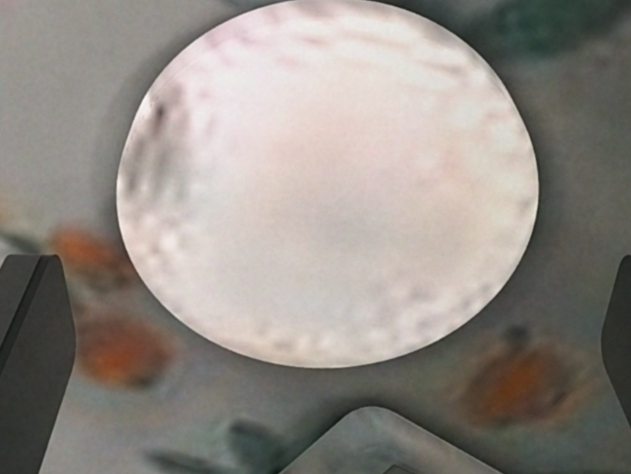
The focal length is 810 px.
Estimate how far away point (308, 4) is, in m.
0.133
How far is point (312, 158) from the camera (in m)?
0.140
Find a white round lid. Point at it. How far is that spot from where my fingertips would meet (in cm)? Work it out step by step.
Where the fingertips would meet: at (338, 275), depth ≈ 13.2 cm
White round lid: at (261, 210), depth ≈ 14.6 cm
Forward = object depth - fingertip depth = 14.6 - 13.2 = 1.4 cm
Right of the fingertips ≈ -1.3 cm
Down from the fingertips ≈ -1.0 cm
Straight-line distance = √(forward² + right² + down²) = √(1.4² + (-1.3)² + (-1.0)²) = 2.2 cm
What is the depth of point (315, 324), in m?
0.161
